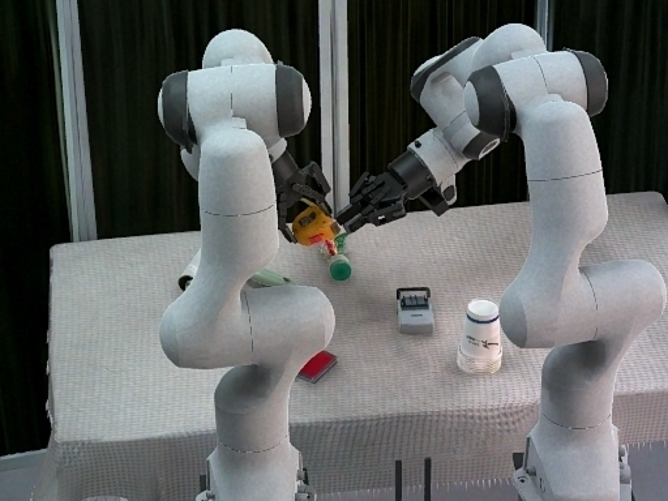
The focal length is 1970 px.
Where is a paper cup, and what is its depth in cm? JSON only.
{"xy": [482, 316], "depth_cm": 328.3}
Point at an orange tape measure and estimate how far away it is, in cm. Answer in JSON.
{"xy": [315, 231], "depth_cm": 341.4}
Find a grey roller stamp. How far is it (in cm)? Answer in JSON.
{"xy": [418, 315], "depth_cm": 344.1}
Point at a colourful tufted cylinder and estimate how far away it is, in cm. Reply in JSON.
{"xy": [345, 269], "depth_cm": 356.6}
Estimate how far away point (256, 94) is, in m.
2.81
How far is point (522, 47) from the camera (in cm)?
300.5
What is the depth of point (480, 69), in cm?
294.4
